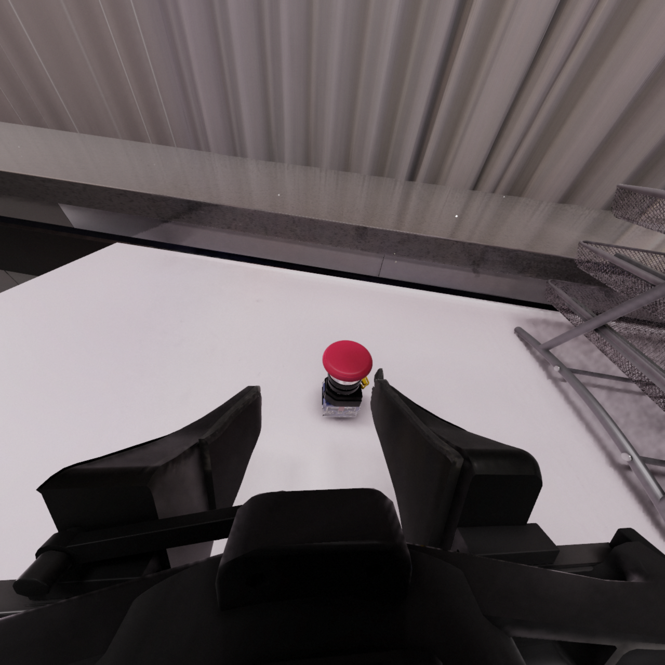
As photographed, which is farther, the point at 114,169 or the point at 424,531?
the point at 114,169

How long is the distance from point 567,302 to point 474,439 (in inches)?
13.12

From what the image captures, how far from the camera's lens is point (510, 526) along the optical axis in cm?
5.4

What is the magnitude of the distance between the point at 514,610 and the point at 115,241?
65.7 cm

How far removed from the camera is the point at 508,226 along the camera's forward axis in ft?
1.370

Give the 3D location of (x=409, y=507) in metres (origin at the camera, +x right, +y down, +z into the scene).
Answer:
(0.026, 0.059, 0.073)

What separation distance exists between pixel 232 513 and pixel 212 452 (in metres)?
0.029

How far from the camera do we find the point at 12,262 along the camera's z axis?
0.501 meters

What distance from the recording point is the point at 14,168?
365mm

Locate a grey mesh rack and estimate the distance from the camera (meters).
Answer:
(609,316), 0.216 meters

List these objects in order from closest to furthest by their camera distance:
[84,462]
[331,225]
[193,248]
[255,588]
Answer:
[255,588] → [84,462] → [331,225] → [193,248]

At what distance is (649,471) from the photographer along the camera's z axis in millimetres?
176

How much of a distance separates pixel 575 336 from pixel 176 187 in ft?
2.062

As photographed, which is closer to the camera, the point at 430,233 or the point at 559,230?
the point at 430,233

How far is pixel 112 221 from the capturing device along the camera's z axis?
399 millimetres

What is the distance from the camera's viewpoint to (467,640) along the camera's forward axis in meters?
0.023

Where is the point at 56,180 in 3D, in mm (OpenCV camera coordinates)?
(-448, -248, 347)

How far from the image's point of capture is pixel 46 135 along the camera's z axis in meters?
0.680
